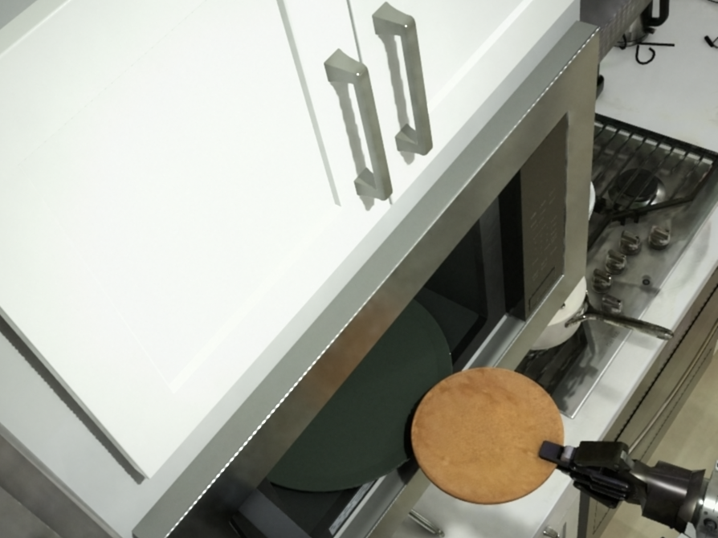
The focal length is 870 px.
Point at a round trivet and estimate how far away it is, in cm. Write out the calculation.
Location: (505, 425)
Opposite edges: (411, 436), (563, 436)
Apparent size = 563 - 411 = 152 px
Physical size ≈ 18.4 cm
Depth = focal length · physical size / apparent size = 870 · 18.4 / 152 = 105.3 cm
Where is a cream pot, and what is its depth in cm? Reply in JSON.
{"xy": [555, 334], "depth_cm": 177.7}
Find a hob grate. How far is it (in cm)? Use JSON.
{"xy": [569, 361], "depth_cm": 181.5}
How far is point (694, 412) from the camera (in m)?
2.721
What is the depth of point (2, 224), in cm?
49.4
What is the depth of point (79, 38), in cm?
48.1
